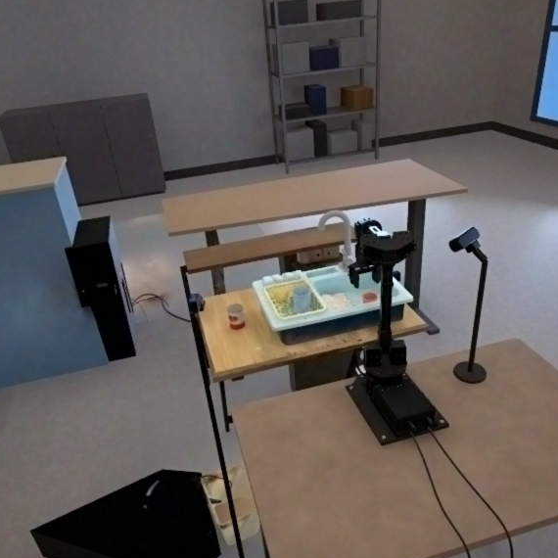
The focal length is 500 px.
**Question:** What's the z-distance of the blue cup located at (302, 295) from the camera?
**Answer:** 4.6 ft

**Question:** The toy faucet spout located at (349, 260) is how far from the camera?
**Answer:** 4.9 ft

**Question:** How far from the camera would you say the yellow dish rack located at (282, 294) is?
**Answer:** 4.7 ft

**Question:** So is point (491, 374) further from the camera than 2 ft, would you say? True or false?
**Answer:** true

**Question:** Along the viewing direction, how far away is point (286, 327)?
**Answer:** 4.2 ft

